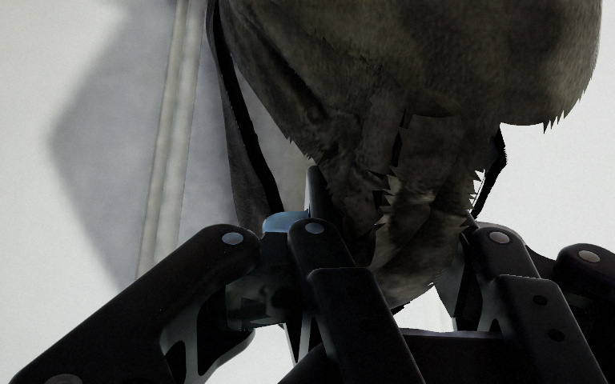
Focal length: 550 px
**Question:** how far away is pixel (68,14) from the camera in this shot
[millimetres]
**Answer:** 255 millimetres.

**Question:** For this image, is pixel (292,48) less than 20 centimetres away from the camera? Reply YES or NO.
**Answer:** YES.

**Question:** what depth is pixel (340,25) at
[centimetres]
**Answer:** 11.2 centimetres.

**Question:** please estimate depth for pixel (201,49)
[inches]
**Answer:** 9.6 inches.

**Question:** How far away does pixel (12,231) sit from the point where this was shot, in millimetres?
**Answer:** 209 millimetres.

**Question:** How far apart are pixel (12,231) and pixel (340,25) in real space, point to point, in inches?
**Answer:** 6.3 inches.

